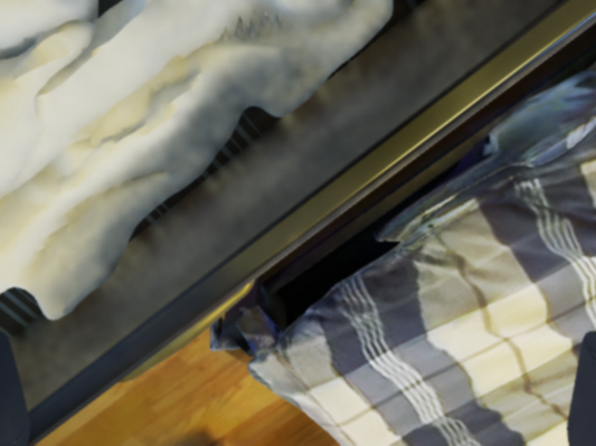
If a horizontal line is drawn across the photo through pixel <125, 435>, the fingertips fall above it.
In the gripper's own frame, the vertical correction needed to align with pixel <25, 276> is 0.023 m down.
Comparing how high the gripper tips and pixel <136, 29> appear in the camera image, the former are lower.
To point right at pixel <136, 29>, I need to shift 0.052 m to the left and 0.054 m up.
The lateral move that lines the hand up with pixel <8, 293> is 0.192 m to the left.
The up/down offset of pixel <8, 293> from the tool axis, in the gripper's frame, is 0.091 m down.
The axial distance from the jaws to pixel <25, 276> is 0.077 m.
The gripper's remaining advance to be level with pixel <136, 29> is 0.079 m.
